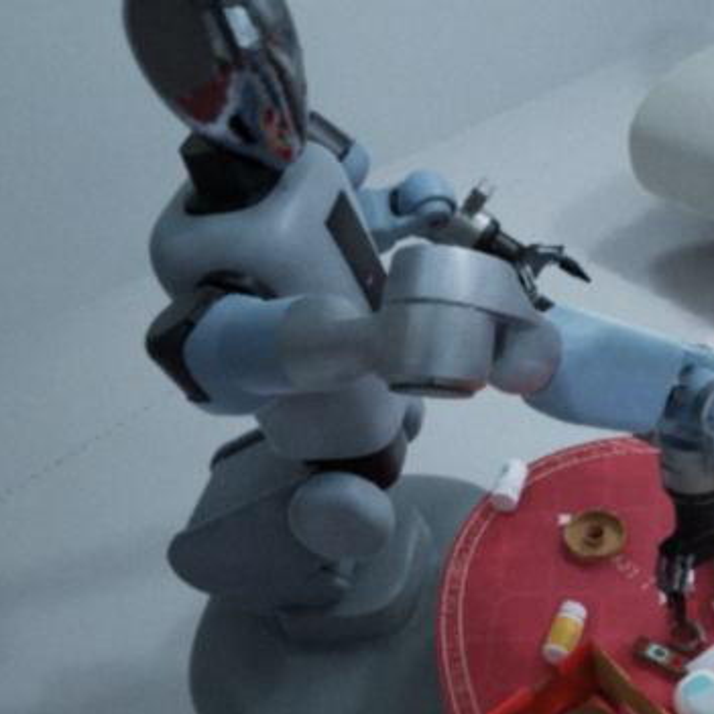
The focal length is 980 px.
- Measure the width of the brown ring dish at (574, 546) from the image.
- roughly 0.083 m
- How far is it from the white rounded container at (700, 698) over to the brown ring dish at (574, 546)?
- That's roughly 0.313 m.
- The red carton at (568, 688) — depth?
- It's 1.140 m away.
